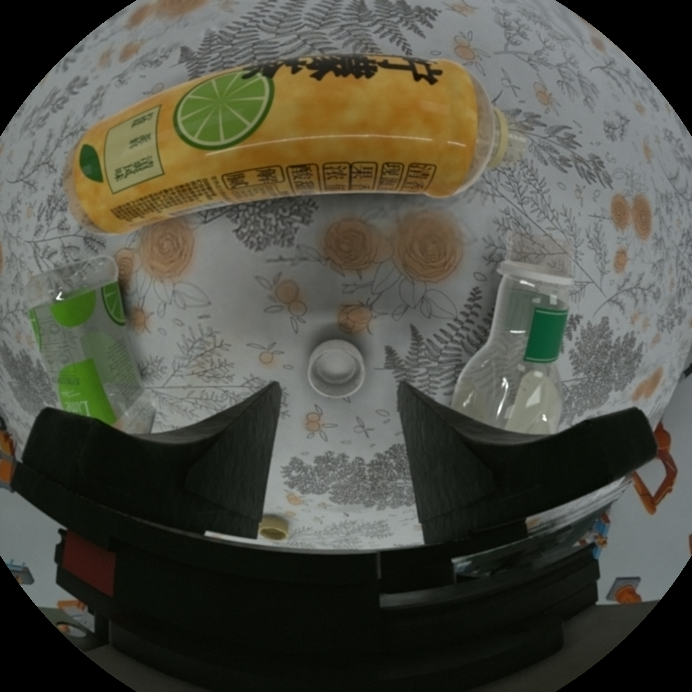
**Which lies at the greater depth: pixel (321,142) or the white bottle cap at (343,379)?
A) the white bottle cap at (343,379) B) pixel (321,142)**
A

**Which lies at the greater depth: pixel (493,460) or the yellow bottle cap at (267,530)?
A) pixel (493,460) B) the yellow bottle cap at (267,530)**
B

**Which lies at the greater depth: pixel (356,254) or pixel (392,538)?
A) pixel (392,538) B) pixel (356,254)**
A

